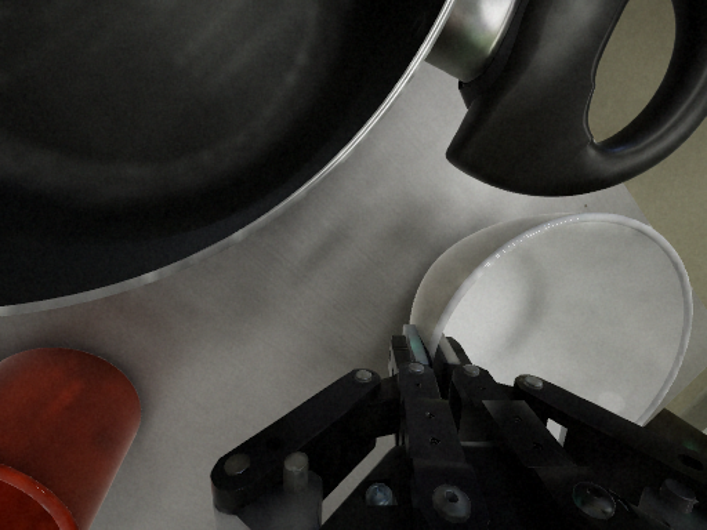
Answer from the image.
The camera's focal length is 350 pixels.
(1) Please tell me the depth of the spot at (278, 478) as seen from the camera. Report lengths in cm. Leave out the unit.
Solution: 8.0
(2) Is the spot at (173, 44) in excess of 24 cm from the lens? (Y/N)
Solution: N
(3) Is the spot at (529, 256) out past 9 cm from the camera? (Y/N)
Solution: Y
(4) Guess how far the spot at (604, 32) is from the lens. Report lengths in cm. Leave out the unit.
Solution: 8.1
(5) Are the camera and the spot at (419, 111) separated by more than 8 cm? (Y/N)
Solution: Y
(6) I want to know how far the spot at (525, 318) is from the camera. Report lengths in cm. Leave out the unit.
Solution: 22.7
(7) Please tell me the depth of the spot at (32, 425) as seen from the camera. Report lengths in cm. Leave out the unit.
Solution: 13.5
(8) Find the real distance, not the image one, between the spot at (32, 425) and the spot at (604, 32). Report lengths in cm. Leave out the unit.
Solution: 22.1
